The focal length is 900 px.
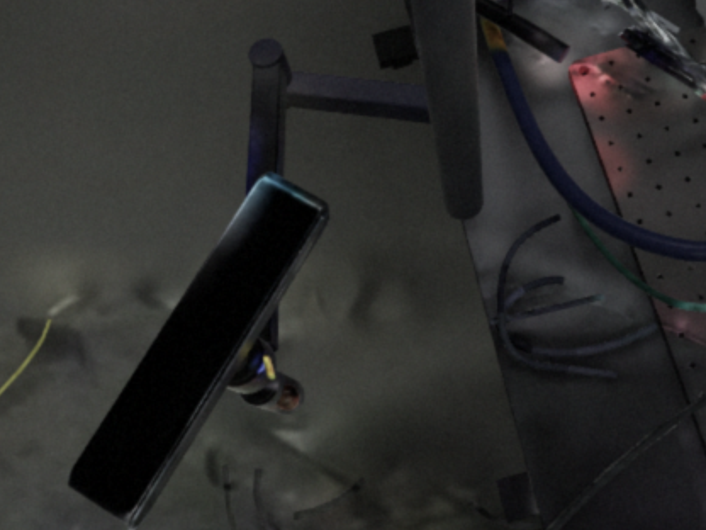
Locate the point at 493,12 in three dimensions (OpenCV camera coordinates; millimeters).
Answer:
(123, -222, 779)

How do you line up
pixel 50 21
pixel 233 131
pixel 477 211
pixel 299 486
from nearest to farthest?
pixel 477 211 → pixel 299 486 → pixel 233 131 → pixel 50 21

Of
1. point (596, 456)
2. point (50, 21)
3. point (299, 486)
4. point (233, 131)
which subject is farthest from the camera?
point (50, 21)

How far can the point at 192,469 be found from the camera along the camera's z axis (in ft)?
5.053

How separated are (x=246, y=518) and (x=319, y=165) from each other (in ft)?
2.106

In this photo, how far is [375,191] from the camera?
1.655 m

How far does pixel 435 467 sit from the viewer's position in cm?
147.1

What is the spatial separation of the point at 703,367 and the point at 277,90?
0.391 metres

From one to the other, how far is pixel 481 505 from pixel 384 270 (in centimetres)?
43.5

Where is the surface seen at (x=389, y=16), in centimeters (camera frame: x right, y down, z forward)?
(7.3, -49.5, 177.8)

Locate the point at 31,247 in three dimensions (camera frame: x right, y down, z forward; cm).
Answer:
(-60.1, -3.4, 173.5)

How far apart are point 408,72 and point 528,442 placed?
1.143 metres

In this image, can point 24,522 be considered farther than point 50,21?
No

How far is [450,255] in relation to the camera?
1588 millimetres

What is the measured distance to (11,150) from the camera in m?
1.816

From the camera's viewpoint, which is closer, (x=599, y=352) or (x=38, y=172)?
(x=599, y=352)

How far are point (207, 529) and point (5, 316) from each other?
55.4 centimetres

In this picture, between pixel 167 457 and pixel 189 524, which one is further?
pixel 189 524

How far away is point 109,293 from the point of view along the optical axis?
1.676 metres

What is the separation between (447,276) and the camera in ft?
5.173

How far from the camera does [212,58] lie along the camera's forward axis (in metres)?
1.812

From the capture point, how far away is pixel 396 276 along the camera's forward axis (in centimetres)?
159.3

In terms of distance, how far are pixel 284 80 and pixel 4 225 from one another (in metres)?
1.291
